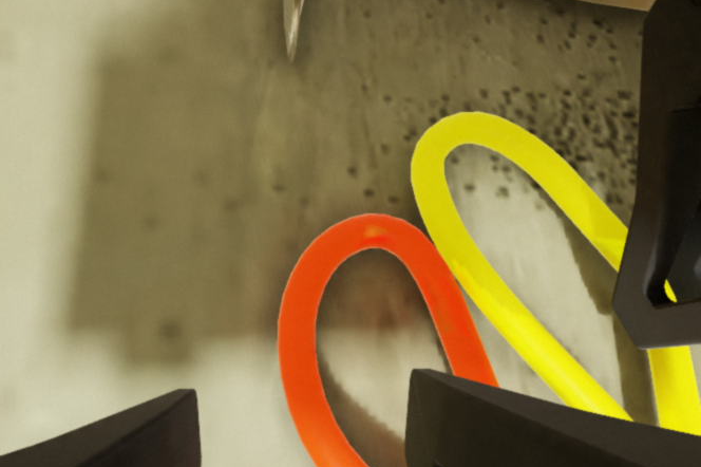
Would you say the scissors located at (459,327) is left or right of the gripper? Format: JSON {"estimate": "right"}
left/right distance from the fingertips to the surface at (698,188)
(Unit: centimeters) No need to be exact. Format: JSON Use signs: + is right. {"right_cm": 8}
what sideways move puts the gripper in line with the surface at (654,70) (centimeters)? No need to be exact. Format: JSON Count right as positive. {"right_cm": 7}
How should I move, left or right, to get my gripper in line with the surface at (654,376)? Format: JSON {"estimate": "right"}
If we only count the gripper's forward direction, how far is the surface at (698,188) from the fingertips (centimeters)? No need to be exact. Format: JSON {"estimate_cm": 4}
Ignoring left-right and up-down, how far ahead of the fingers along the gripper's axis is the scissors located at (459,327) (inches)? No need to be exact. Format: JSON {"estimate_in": 2}
